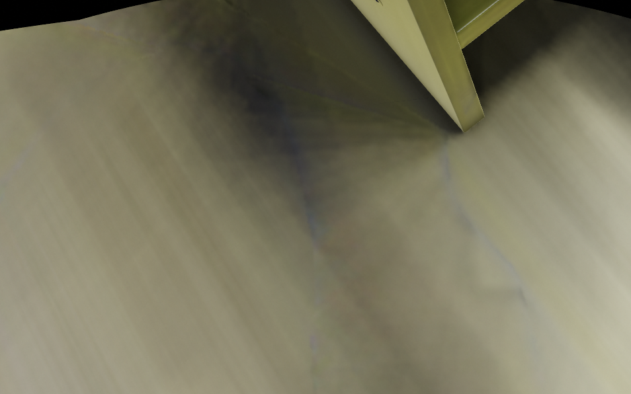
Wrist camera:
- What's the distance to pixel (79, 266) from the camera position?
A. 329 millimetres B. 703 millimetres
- A. 329 millimetres
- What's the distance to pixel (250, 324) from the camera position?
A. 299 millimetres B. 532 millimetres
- A. 299 millimetres
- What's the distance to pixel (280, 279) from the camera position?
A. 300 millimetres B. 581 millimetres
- A. 300 millimetres
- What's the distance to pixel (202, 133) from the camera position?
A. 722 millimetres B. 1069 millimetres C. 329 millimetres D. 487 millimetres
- C. 329 millimetres
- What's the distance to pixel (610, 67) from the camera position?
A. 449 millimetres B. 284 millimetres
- B. 284 millimetres
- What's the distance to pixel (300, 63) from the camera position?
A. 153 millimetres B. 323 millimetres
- B. 323 millimetres
